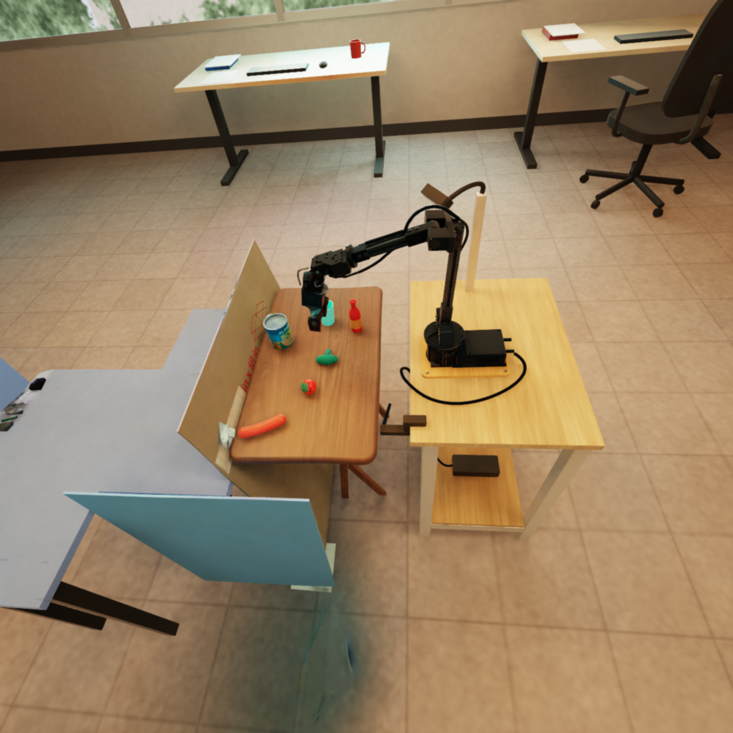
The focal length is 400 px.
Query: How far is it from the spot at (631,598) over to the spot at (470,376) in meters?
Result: About 0.95m.
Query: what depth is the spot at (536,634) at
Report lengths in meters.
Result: About 1.23m.
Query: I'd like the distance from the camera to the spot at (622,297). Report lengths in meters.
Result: About 2.14m.
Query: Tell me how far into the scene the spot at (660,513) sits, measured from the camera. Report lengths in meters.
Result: About 1.43m.
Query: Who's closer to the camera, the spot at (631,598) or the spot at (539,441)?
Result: The spot at (539,441).
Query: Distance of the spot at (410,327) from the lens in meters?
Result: About 1.15m.
